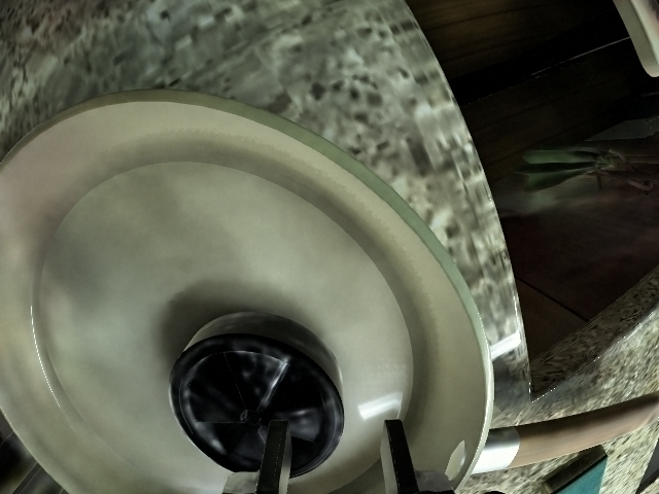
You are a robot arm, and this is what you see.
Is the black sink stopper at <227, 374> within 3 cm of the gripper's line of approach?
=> No.
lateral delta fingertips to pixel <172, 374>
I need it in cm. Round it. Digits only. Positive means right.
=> -8
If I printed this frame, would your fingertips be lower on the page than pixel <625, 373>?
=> Yes.
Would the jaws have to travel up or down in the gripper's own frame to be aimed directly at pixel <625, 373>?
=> down
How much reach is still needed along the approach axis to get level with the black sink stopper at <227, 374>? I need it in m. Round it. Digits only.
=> 0.03
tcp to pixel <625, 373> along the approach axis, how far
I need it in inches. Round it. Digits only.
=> 2
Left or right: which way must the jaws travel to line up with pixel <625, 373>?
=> right
